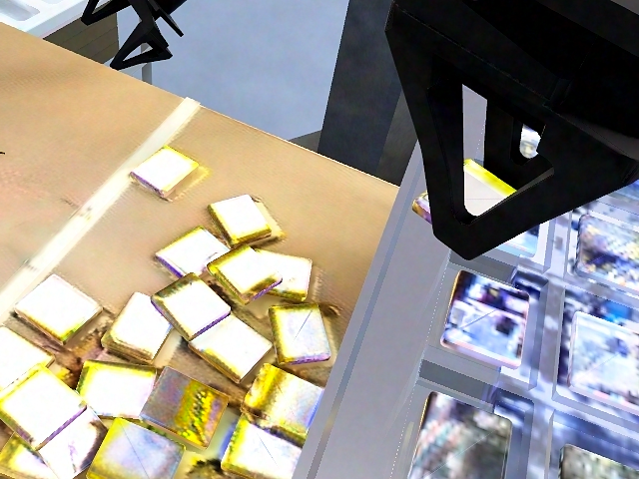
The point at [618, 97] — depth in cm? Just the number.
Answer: 12.9
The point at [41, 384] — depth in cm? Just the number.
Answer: 27.8
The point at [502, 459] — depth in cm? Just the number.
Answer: 18.8
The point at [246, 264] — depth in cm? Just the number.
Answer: 34.1
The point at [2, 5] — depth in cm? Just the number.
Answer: 106.1
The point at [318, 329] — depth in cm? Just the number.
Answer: 32.8
